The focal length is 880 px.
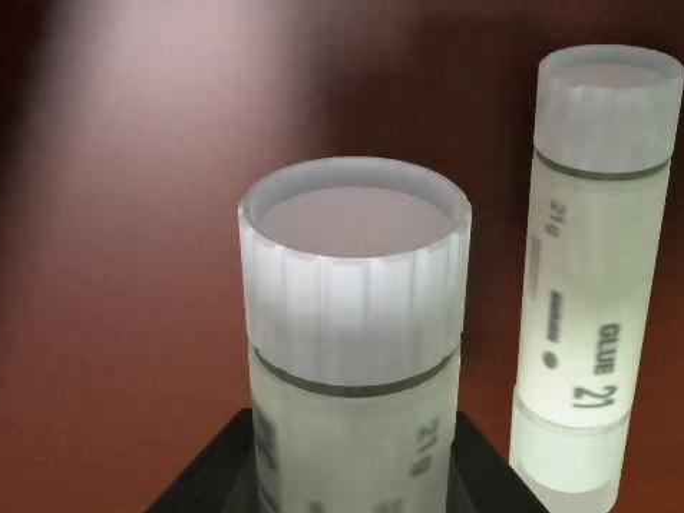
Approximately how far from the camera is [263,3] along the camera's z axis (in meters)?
0.15

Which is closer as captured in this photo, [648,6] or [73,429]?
[648,6]

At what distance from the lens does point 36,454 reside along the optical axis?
0.692 ft

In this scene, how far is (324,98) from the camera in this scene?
0.537ft

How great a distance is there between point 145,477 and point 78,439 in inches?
0.75

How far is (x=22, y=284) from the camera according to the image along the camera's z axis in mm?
186

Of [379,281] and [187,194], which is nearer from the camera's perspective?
[379,281]

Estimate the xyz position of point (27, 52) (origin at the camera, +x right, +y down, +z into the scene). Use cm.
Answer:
(-5.7, -3.7, 16.0)

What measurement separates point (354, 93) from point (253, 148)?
2.2 centimetres

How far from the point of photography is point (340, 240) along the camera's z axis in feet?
0.29

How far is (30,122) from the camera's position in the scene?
0.17 m

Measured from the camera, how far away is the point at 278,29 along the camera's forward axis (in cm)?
15.7

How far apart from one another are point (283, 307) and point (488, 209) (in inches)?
3.85

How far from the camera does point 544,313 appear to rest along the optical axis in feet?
0.54

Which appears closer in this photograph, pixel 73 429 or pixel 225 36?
pixel 225 36

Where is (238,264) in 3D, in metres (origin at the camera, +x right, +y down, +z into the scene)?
(-0.021, 0.002, 0.183)

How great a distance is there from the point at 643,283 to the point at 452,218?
0.265 ft
